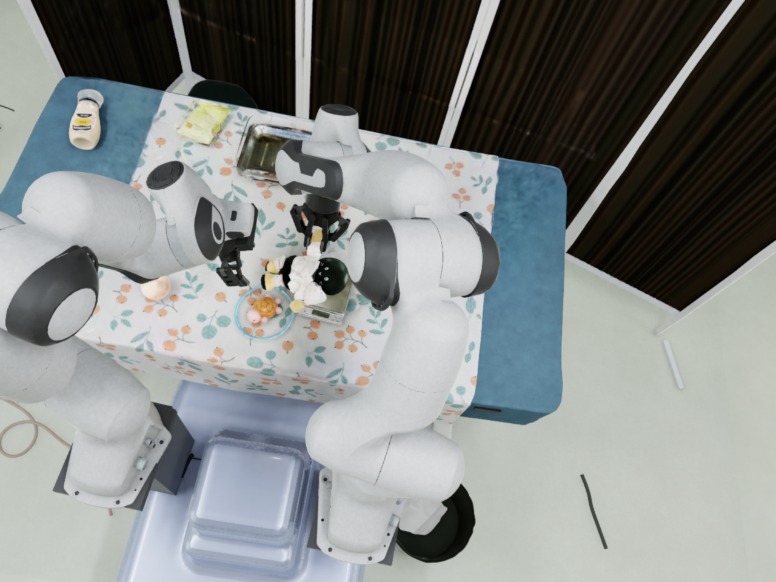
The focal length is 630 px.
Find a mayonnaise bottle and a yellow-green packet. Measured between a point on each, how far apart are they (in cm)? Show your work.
Mayonnaise bottle: at (80, 130), depth: about 153.6 cm
Yellow-green packet: at (207, 116), depth: about 164.3 cm
Difference across the image: about 28.9 cm
Depth difference = 164.3 - 153.6 = 10.7 cm
Straight-line distance = sqrt(difference across the image^2 + depth difference^2) = sqrt(28.9^2 + 10.7^2) = 30.8 cm
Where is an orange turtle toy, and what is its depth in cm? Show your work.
Position in the image: (263, 308)
Opposite edges: (248, 320), (279, 299)
Size in the image = sqrt((279 - 248)^2 + (320 - 299)^2) = 37 px
Real size: about 8.6 cm
Distance from the camera = focal length * real size / size in the image = 630 * 8.6 / 37 = 146.4 cm
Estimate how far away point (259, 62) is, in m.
2.130
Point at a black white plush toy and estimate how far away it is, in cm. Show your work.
Position in the image: (308, 267)
Opposite edges: (290, 255), (321, 303)
Size in the image = sqrt((321 - 290)^2 + (303 - 255)^2) = 57 px
Real size: about 12.6 cm
Distance from the camera = focal length * real size / size in the image = 630 * 12.6 / 57 = 139.3 cm
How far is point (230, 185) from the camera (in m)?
1.576
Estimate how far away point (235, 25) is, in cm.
204.4
